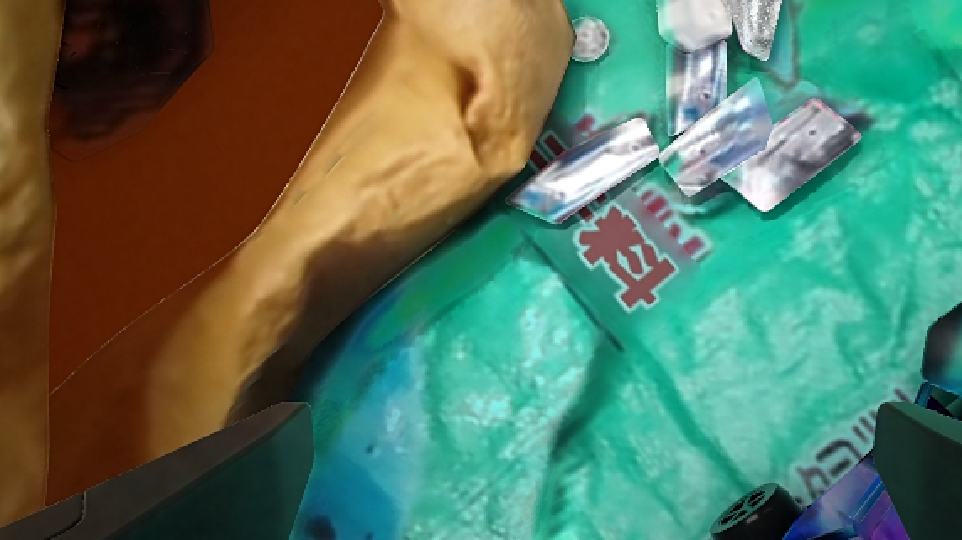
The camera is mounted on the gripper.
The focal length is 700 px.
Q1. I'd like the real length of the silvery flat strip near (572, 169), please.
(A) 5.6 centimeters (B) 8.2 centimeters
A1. A

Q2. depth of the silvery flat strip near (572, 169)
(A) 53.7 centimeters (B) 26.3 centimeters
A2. B

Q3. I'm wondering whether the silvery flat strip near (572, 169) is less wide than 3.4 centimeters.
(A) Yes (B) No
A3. A

